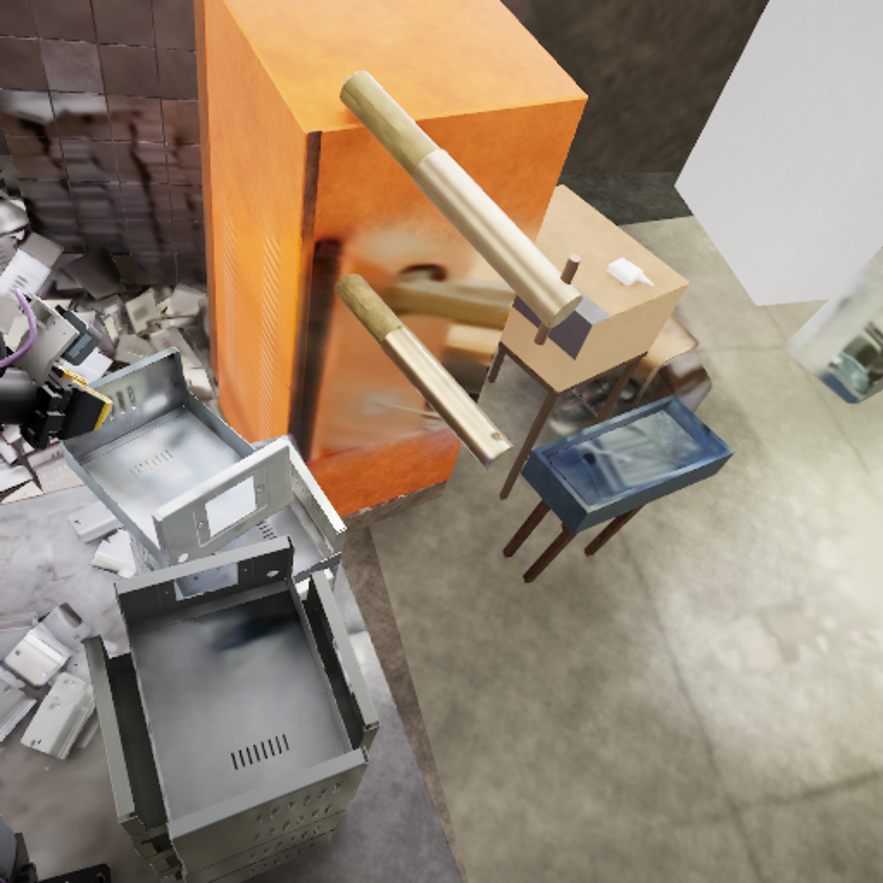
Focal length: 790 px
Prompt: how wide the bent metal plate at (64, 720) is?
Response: I'd estimate 6.2 centimetres.

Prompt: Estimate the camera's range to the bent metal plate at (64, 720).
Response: Its depth is about 95.5 centimetres.

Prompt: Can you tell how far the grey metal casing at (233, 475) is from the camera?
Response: About 77.9 centimetres.

